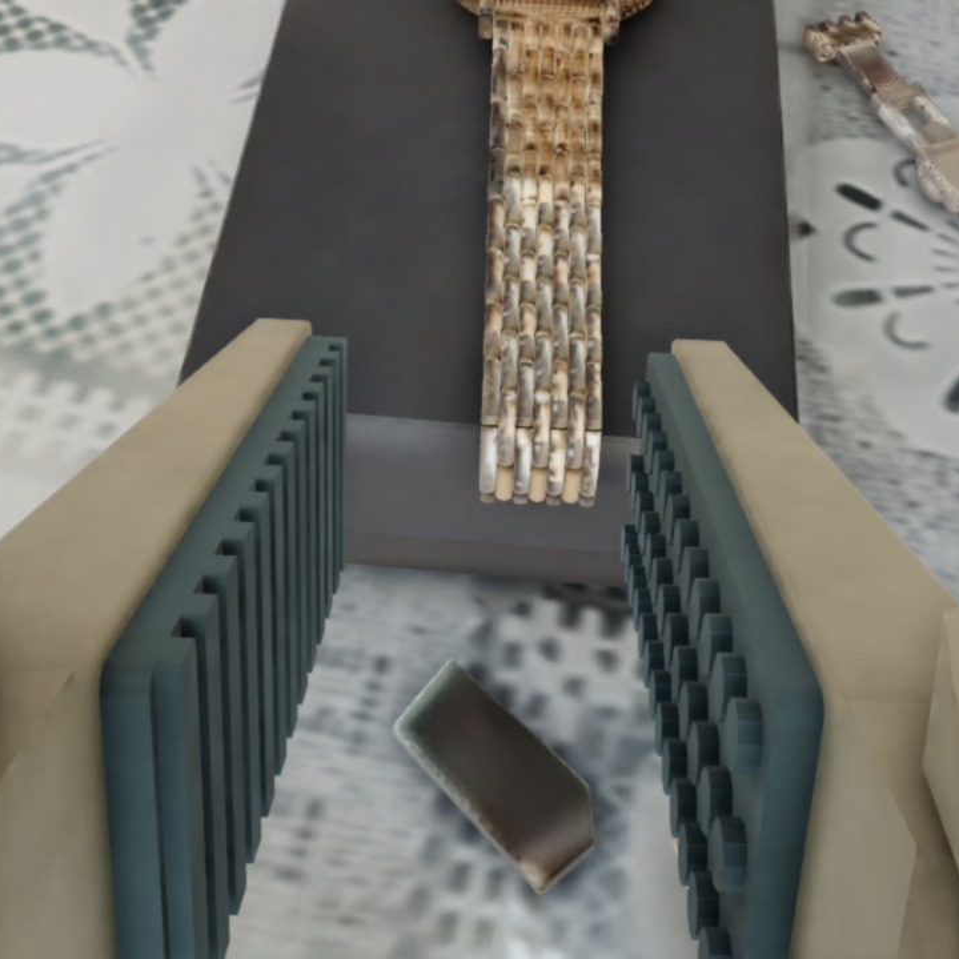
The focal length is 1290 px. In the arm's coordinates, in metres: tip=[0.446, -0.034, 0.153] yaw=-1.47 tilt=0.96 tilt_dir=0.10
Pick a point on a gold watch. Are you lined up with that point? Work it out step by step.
Gold watch: at (512, 29)
Going straight down, the gripper lands at: (479, 736)
Gap right in the image: about 0.000 m
Gap up in the image: about 0.080 m
Image right, in the arm's axes = (cos(yaw), sin(yaw)) = (cos(-1.47), sin(-1.47)) = (0.101, -0.995)
Image up, in the arm's axes = (-sin(yaw), cos(yaw)) = (0.995, 0.101)
Move = gap right * image right + gap up * image up = 0.000 * (0.101, -0.995) + 0.080 * (0.995, 0.101) = (0.080, 0.008) m
Goal = tip + move = (0.446, -0.034) + (0.080, 0.008) = (0.526, -0.026) m
Distance to move = sqrt(0.080^2 + 0.008^2) = 0.080 m
Lined up (within 0.02 m)? 0.080 >= 0.02, so no
